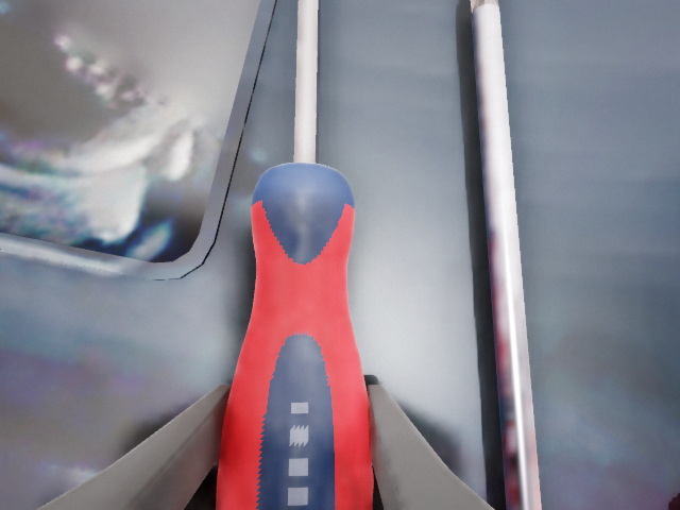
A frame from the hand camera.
> Tell me which of the spot at (x=338, y=351) and the spot at (x=438, y=355) is more distant from the lens.
the spot at (x=438, y=355)
> Can you measure the spot at (x=323, y=46) to the spot at (x=474, y=317)?
about 8.1 cm
> how about the spot at (x=474, y=317), is it farther than 4.2 cm from the camera
yes
> what depth is the spot at (x=179, y=258) at
about 10.3 cm
> Report the depth value at the spot at (x=659, y=82).
about 11.3 cm
> The spot at (x=659, y=82) is how far from the spot at (x=13, y=418)?
about 18.1 cm
> Is the spot at (x=323, y=46) less than 6.1 cm from the camera?
no
> How far away does the spot at (x=13, y=418) sit from the point where this was shot?
about 9.8 cm
